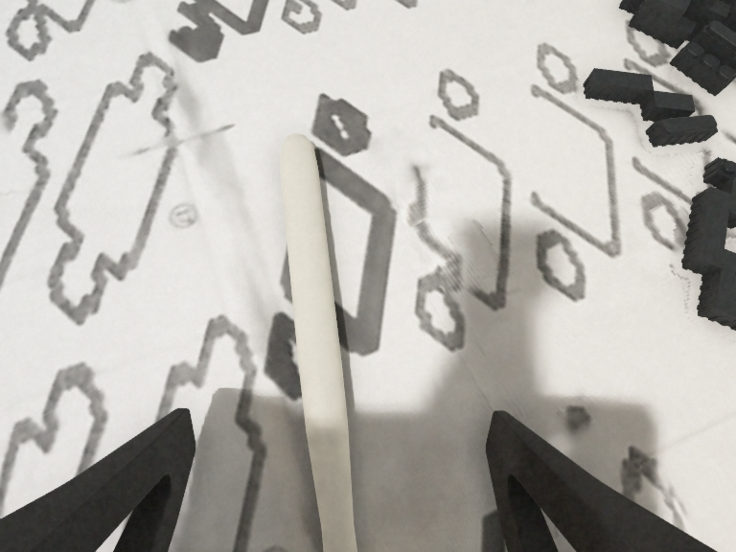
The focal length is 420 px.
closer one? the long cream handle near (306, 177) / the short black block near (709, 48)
The long cream handle

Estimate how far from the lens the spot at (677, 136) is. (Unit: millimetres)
Around 149 millimetres

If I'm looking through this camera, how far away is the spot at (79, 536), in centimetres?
Around 6.3 centimetres

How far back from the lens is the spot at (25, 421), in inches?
Around 4.4 inches

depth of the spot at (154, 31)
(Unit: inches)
Around 6.2 inches

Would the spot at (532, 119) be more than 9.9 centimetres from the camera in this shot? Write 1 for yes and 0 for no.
1

